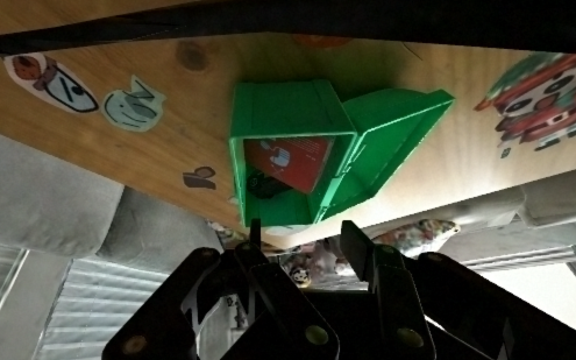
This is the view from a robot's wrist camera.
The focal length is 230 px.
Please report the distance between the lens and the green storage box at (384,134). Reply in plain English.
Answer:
About 9.0 in from the camera.
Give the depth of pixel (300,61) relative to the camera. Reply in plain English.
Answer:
6.6 in.
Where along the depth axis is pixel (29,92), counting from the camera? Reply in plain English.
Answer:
Maybe 5.9 in.
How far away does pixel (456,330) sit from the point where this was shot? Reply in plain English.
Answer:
Looks like 4.1 in.
